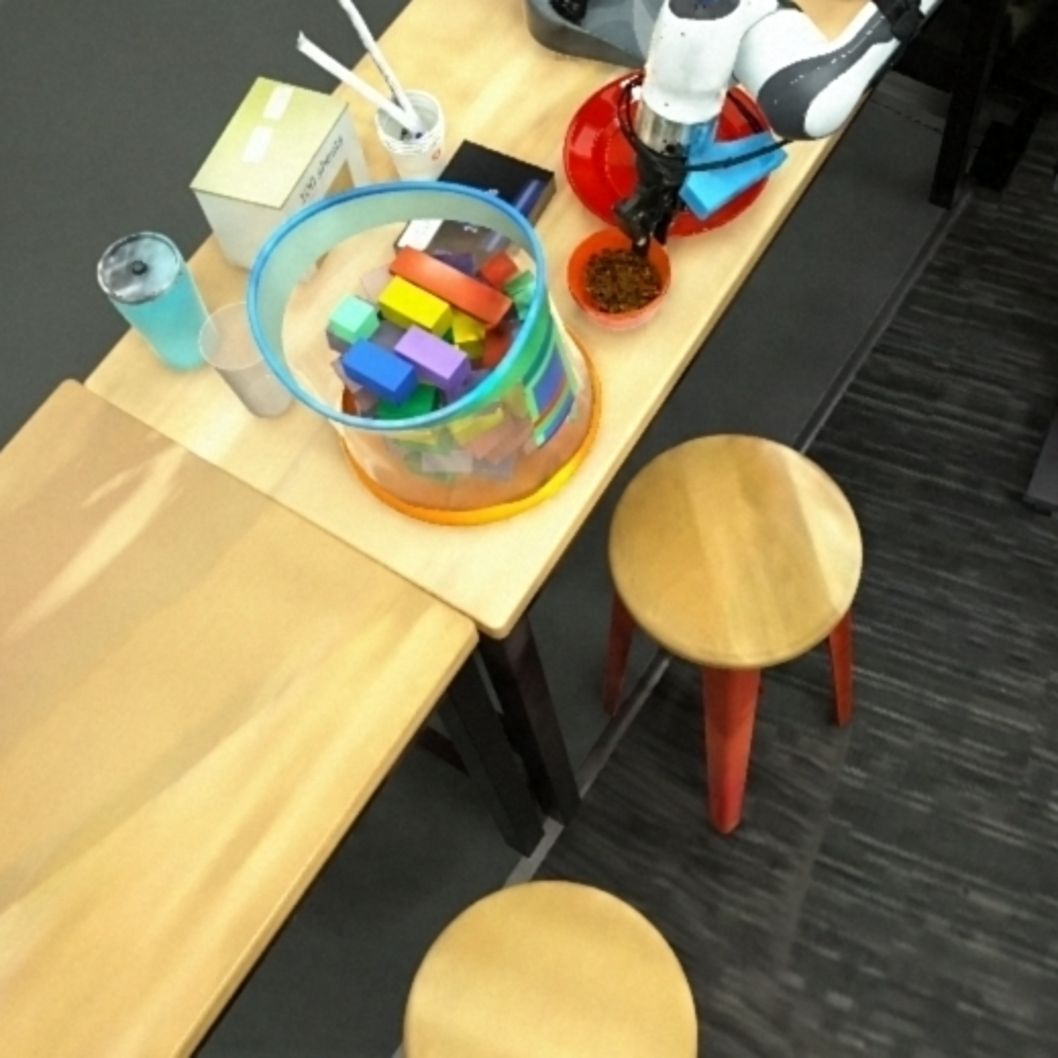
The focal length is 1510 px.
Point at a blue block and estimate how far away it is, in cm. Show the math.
Pixel: (372, 359)
Edges: (346, 352), (413, 390)
Span in the image = √((413 - 346)² + (390 - 352)²) = 77 px
Real span ≈ 7.6 cm
Distance = focal length × real span / span in the image = 1510 × 7.6 / 77 = 149.0 cm
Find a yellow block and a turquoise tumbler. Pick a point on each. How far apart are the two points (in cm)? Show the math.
Yellow block: at (406, 312), depth ≈ 151.9 cm
Turquoise tumbler: at (135, 282), depth ≈ 164.0 cm
Gap across the image ≈ 31.2 cm
Depth gap = 164.0 - 151.9 = 12.1 cm
Distance = √(gap across the image² + depth gap²) = √(31.2² + 12.1²) = 33.5 cm
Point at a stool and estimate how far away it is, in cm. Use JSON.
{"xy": [761, 533], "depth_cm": 196.1}
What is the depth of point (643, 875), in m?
2.429
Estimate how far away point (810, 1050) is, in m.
2.287
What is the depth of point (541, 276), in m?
1.475
